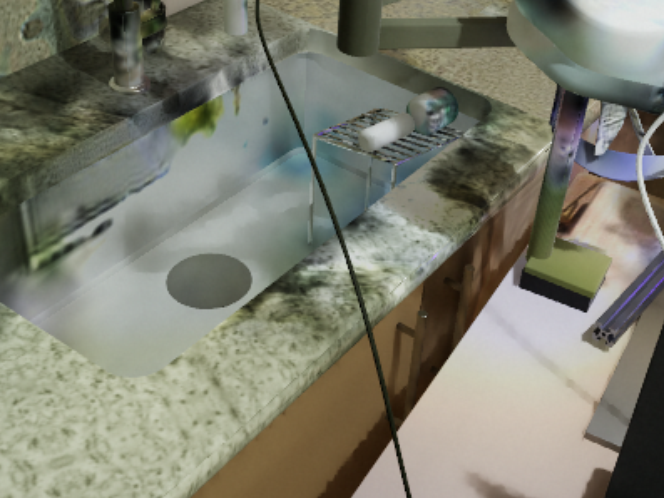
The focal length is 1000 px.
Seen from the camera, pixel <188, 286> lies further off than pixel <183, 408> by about 0.44 metres.
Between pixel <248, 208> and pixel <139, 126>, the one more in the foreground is pixel <139, 126>.
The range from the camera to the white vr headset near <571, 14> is 0.83 metres.
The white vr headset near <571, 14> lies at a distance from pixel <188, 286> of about 0.67 metres.
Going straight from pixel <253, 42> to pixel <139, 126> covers 0.23 metres.
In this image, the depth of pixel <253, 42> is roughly 1.39 metres.
